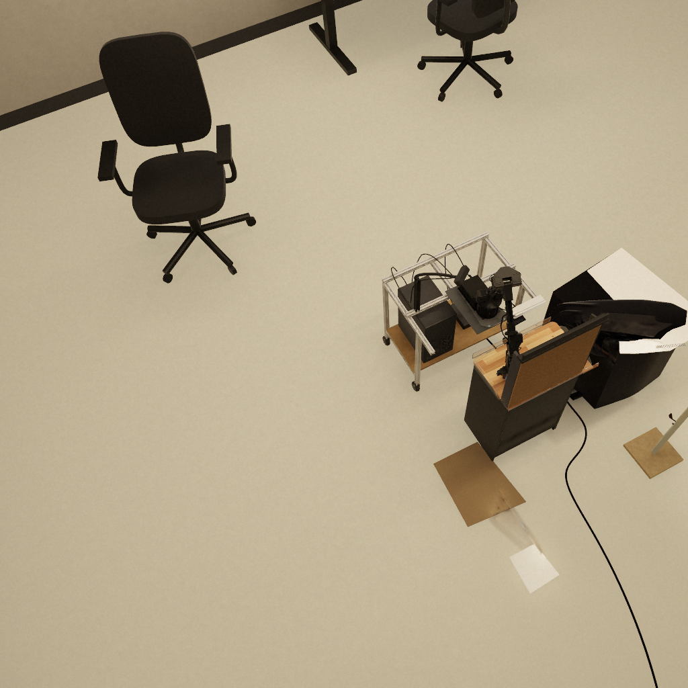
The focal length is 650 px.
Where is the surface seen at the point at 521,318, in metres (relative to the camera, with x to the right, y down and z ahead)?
(0.743, -0.106, 2.720)

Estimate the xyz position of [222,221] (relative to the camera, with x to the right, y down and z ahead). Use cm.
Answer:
(-69.3, -70.1, 370.2)

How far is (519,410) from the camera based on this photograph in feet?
8.39

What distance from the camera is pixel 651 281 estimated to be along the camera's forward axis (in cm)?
280.1

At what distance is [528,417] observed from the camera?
267.9 centimetres

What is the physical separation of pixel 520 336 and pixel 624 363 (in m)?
0.67

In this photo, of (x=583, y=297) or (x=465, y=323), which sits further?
(x=465, y=323)

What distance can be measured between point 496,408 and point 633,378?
747mm

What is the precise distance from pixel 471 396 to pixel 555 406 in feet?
1.15

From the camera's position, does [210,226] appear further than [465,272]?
Yes

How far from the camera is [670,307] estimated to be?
270.2cm

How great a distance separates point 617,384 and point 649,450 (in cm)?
32.9

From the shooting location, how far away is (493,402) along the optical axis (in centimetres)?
259.7

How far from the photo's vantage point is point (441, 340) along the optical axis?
294.1cm

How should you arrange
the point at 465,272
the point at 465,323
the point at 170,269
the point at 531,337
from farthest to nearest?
the point at 170,269, the point at 465,323, the point at 531,337, the point at 465,272

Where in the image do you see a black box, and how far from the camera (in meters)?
[609, 379], 2.822 meters

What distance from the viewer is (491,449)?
2.87 meters

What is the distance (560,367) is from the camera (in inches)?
93.96
